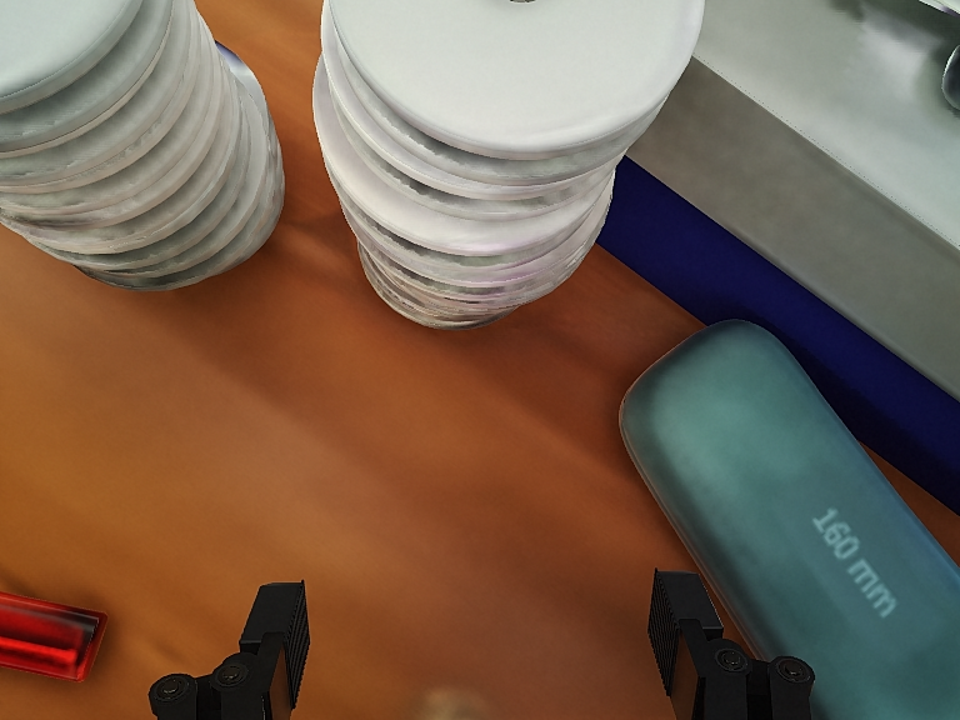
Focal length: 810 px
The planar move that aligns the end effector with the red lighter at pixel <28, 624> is 0.14 m left and 0.06 m down.
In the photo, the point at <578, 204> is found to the right of the gripper.
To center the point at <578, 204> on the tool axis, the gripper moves 0.02 m right and 0.08 m up.
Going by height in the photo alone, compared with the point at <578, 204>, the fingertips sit lower.
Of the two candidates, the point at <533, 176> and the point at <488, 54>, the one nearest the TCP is the point at <533, 176>.
